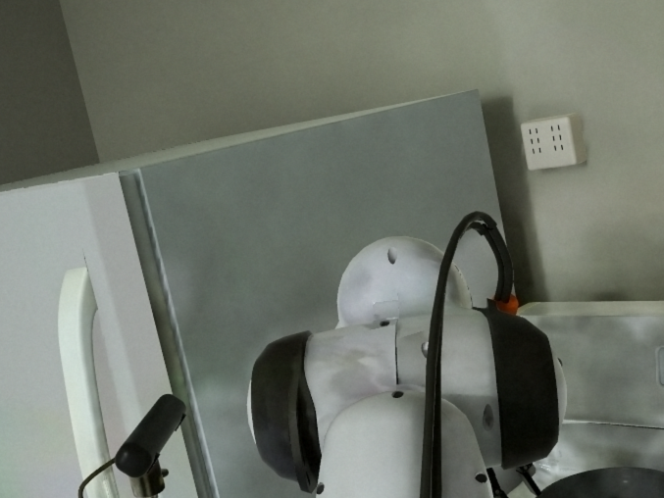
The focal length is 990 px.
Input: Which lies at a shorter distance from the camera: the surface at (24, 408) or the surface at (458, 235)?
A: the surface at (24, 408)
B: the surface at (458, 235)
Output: B
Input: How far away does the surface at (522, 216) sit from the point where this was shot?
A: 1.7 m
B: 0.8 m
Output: A
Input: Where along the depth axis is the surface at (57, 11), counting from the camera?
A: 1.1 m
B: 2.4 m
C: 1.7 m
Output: B
